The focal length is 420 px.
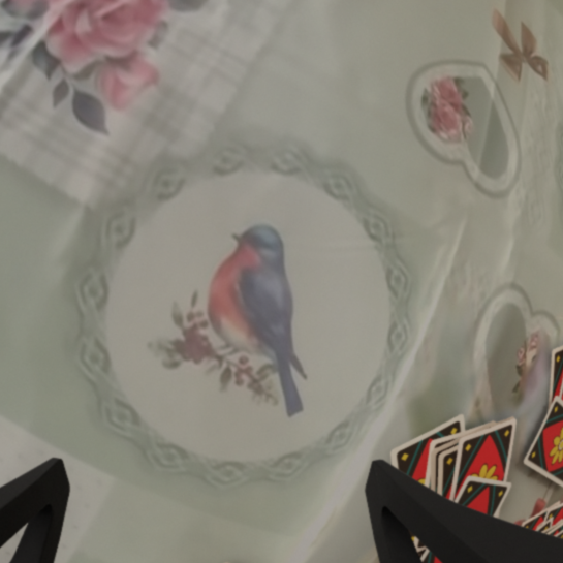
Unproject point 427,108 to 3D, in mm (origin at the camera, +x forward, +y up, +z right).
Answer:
(232, 100, 92)

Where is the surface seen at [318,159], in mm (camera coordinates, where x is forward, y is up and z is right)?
(209, 62, 20)

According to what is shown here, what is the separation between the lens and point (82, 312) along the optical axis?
17.4 cm

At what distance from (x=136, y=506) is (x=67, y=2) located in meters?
0.264

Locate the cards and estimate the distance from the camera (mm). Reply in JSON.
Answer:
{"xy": [496, 447], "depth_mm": 247}

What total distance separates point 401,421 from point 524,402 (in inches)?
4.33

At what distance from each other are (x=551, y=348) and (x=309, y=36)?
0.273 metres

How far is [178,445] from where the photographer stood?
0.189 metres

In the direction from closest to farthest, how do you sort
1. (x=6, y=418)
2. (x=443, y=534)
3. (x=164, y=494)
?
(x=443, y=534) < (x=6, y=418) < (x=164, y=494)

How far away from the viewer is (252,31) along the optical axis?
19.7cm

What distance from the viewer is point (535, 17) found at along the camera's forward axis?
281 mm

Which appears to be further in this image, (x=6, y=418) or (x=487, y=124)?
(x=487, y=124)

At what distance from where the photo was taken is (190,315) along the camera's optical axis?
190 millimetres

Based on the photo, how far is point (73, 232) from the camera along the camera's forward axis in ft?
0.565

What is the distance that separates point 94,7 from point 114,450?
0.225 meters

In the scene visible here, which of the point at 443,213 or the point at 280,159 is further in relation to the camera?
the point at 443,213

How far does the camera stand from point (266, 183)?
200 millimetres

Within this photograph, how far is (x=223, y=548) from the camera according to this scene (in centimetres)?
19.7
